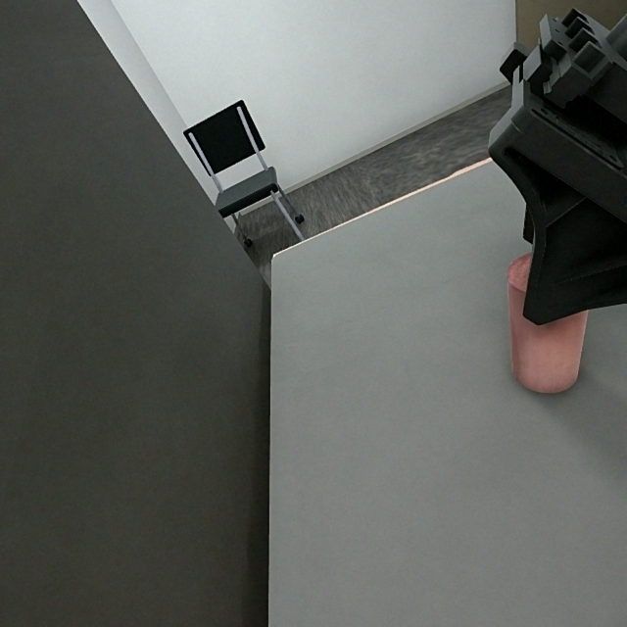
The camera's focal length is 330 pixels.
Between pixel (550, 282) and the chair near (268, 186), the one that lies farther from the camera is the chair near (268, 186).
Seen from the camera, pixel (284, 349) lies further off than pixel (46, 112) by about 14.6 centimeters.
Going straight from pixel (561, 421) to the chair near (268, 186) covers 201.8 centimeters.
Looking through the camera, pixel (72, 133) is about 28.5 centimeters away.
